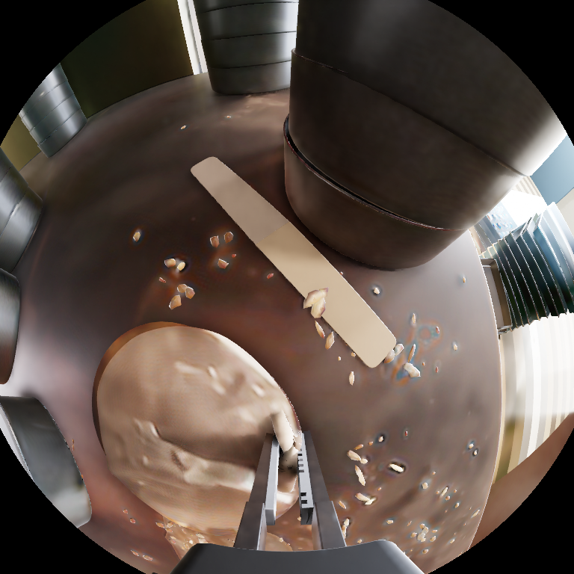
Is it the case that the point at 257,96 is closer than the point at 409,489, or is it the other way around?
the point at 409,489

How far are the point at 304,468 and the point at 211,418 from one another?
6.0 centimetres

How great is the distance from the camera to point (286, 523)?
0.08 metres

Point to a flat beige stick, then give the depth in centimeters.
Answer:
(283, 247), 14.5 centimeters

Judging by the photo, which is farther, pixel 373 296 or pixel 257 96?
pixel 257 96

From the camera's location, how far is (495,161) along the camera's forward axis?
0.04 metres

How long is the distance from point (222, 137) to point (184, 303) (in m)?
0.18

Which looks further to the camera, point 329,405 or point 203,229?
point 203,229

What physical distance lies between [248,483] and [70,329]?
187 millimetres

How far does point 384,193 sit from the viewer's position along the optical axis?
0.08m

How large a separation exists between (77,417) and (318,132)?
26.0cm

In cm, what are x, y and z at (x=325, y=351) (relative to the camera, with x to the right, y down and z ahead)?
(2.3, 3.8, 12.5)

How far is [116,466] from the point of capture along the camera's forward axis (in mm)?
83

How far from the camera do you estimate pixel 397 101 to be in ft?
0.15

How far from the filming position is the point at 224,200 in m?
0.16

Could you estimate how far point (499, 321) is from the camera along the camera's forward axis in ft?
2.14

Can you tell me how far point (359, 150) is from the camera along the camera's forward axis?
0.237 feet

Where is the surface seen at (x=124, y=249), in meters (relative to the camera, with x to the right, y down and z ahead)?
(-0.137, -0.032, 0.149)
